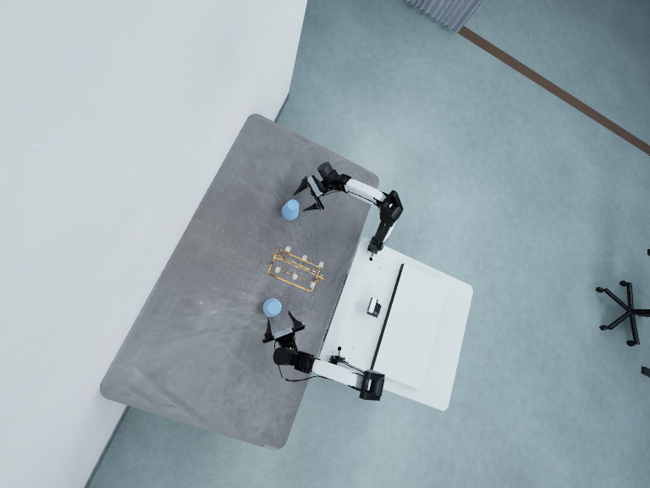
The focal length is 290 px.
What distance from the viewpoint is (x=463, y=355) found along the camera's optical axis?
2.36m

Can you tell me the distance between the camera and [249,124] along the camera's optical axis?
1.46 m

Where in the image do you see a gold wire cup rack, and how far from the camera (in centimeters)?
(322,265), 126.9 centimeters

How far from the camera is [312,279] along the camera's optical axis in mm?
1392

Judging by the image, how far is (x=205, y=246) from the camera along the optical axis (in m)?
1.29

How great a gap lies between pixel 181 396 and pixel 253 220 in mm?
792

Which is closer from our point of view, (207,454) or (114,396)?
(114,396)

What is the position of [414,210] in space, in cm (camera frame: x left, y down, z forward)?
(-77.9, -29.2, 251.2)

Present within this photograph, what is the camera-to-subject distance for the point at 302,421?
6.384ft

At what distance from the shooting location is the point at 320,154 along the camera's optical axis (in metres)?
1.54

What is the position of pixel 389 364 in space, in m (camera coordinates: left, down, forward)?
(-0.309, 0.576, 1.375)

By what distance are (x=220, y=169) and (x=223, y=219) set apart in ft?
0.81

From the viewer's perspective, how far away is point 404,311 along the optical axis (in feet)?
4.75

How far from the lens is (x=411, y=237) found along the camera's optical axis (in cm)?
245.2

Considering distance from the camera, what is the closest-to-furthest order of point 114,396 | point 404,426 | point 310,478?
point 114,396 < point 310,478 < point 404,426

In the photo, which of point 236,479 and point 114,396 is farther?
point 236,479

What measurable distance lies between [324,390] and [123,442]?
1.23 metres

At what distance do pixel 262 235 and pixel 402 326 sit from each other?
0.82 m
